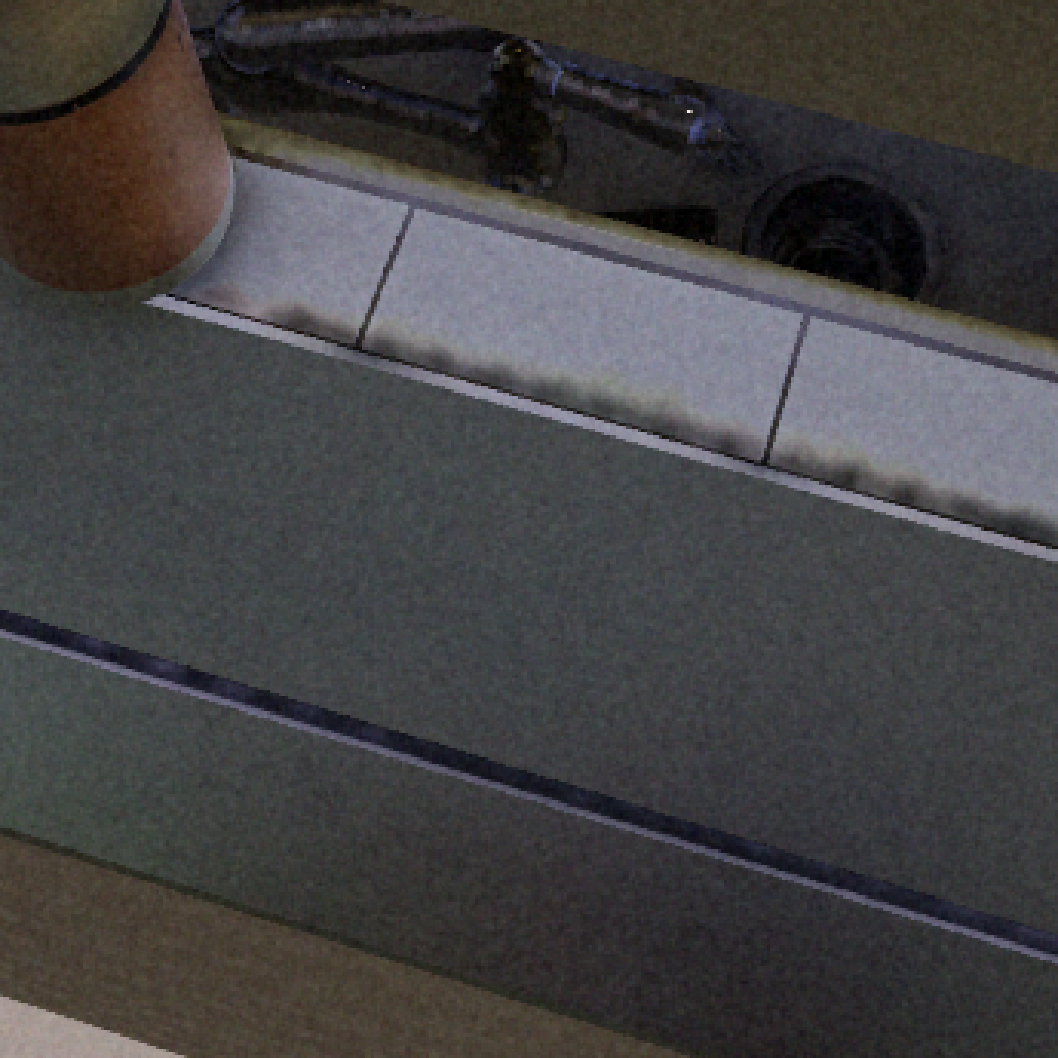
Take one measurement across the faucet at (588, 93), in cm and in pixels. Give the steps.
Physical size ≈ 8.2 cm
Endpoints: (491, 60), (726, 141)
Size in the image = √((726 − 491)² + (141 − 60)²) = 249 px
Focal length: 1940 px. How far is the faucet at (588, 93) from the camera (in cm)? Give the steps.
Depth = focal length × physical size ÷ size in the image = 1940 × 8.2 ÷ 249 = 63.9 cm
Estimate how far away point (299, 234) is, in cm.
51.9
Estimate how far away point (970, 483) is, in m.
0.49
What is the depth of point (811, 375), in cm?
50.3
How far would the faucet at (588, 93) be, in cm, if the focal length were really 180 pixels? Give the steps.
Depth = focal length × physical size ÷ size in the image = 180 × 8.2 ÷ 249 = 5.9 cm
